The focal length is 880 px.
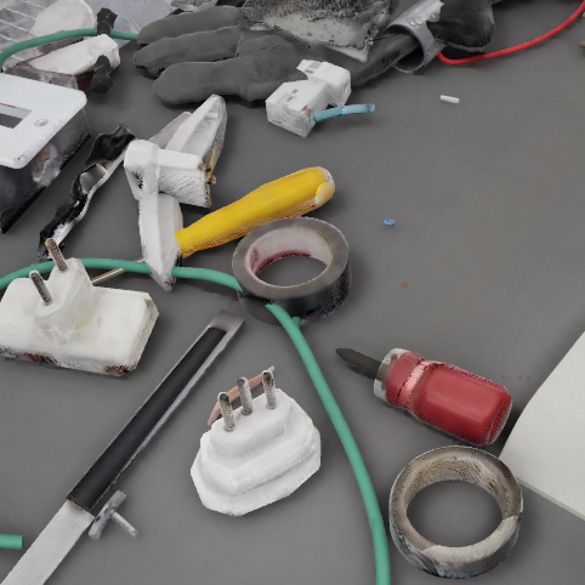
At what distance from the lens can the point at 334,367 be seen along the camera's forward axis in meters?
0.40

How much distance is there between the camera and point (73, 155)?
532 mm

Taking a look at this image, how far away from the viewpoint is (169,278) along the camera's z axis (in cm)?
44.1

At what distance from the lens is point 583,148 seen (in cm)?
49.5

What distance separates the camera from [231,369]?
409 mm

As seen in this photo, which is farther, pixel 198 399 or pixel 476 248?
pixel 476 248

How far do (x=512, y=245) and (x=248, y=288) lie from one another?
5.40 inches

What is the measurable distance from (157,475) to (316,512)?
71mm

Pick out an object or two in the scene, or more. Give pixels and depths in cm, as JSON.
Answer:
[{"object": "off-white curved handle", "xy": [572, 402], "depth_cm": 34.1}, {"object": "red stubby screwdriver", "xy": [467, 407], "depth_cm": 35.4}, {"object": "dark grey glove", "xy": [261, 39], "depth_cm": 55.9}, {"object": "white switch cover plate", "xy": [51, 100], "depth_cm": 49.2}]

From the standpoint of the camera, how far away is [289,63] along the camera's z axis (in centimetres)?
54.6

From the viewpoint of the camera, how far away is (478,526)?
1.120 feet

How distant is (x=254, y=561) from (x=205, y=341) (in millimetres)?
114

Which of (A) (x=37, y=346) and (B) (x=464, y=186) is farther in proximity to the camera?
(B) (x=464, y=186)

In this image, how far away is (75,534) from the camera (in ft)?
1.15

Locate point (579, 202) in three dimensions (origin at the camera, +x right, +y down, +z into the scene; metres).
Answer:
(0.149, -0.047, 0.465)

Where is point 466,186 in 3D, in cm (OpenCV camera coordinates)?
(9.4, -5.7, 48.2)

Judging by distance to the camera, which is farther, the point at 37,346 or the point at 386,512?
the point at 37,346

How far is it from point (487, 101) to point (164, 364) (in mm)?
258
